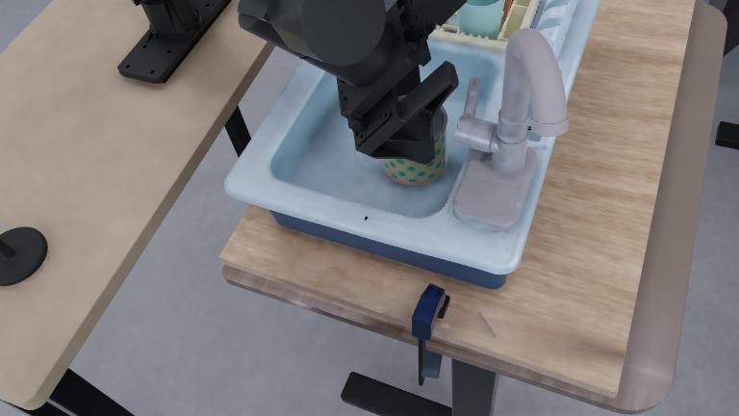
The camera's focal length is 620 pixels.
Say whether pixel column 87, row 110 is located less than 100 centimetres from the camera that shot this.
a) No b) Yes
b)
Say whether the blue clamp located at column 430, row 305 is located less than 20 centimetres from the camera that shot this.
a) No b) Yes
a)
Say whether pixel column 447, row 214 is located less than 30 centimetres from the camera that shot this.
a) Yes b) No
b)
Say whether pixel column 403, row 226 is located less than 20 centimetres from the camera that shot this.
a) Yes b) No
b)
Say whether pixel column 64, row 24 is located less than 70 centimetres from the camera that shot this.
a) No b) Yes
a)
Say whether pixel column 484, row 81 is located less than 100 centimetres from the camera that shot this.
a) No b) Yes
b)
